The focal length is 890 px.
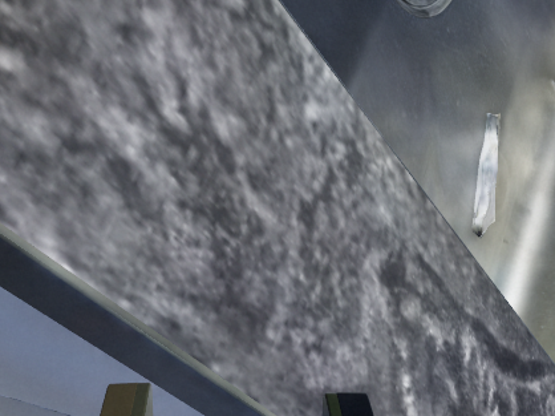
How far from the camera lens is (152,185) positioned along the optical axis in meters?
0.189

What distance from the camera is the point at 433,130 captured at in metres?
0.587

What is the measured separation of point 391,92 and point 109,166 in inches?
15.08

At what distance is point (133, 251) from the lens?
18.6 cm

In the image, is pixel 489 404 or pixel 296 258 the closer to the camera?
pixel 296 258

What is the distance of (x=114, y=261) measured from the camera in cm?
18.2

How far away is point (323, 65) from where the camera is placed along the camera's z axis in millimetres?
235

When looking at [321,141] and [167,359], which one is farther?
[321,141]

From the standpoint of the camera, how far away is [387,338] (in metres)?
0.269

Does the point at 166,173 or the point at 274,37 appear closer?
the point at 166,173

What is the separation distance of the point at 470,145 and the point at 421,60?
8.8cm

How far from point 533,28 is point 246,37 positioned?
0.538 m

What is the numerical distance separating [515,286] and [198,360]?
51.1cm

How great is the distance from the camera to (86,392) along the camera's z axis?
0.405 meters

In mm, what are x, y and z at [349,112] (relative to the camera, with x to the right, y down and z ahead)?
(20, -26, 246)

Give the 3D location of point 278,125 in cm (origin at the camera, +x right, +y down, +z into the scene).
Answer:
(0.0, -2.1, 22.2)

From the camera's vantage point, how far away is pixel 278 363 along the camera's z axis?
22.7 centimetres
